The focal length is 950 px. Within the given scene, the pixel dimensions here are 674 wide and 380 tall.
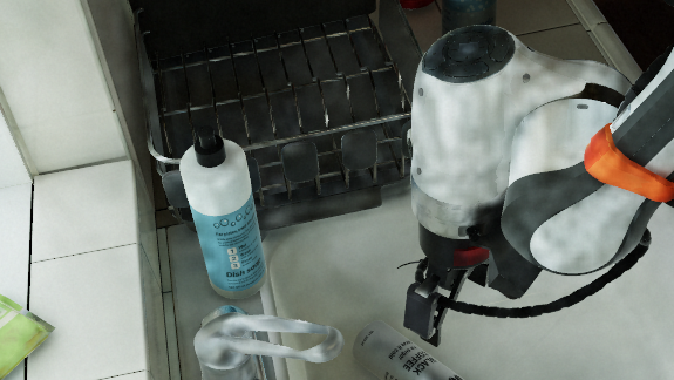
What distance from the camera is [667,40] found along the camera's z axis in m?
2.721

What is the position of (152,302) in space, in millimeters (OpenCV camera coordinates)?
(-181, 110, 915)

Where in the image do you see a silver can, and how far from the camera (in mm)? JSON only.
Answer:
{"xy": [399, 370], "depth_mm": 1070}

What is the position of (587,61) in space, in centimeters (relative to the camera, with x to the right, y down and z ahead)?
(19.7, -10.0, 77.2)

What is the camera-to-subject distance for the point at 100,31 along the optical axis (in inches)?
36.31

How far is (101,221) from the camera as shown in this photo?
94.6 centimetres

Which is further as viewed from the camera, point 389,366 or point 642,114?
point 389,366

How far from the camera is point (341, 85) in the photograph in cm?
118.2

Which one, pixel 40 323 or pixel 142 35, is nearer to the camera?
pixel 40 323

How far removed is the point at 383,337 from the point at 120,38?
458 mm

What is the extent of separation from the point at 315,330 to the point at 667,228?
46.7 cm

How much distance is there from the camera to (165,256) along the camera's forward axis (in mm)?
1024

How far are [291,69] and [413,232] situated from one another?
0.275m

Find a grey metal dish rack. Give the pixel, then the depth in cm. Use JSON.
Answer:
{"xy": [403, 58], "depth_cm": 111.4}

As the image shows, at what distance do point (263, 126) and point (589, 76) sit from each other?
0.478 m

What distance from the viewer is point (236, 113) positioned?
3.806 feet

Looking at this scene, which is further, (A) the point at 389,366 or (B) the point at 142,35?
(B) the point at 142,35

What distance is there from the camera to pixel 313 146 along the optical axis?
933mm

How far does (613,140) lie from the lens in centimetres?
65.0
